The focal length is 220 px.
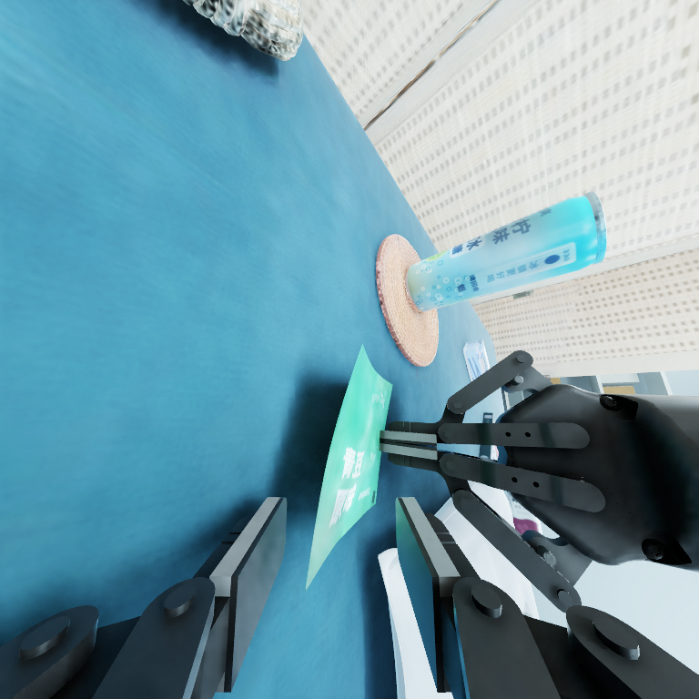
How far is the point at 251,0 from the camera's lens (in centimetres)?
10.1

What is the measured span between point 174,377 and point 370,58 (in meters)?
0.525

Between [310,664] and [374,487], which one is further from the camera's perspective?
[374,487]

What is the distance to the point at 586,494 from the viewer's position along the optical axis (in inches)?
3.96

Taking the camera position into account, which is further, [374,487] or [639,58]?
[639,58]

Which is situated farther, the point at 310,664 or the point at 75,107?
the point at 310,664

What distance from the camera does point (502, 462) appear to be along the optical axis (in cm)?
12.8

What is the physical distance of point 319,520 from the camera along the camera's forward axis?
0.258 ft

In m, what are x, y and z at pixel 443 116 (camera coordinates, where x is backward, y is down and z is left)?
(-0.386, -0.414, -0.168)

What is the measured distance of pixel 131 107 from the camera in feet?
0.271

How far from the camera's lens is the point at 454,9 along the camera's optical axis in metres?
0.299

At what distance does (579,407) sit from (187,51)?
26.6 cm

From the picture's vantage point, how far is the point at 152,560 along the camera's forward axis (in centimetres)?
6.9

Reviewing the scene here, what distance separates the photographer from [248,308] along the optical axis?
0.348ft

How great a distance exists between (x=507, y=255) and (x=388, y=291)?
0.101 metres

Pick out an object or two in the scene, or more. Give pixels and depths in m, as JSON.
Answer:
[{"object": "green flat packet", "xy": [354, 430], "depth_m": 0.105}, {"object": "round woven coaster", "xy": [410, 339], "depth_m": 0.229}, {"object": "blue drink can", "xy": [511, 255], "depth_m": 0.179}]

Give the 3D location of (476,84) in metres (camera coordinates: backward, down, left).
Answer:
(-0.349, -0.427, -0.205)

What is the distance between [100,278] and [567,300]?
3.709 ft
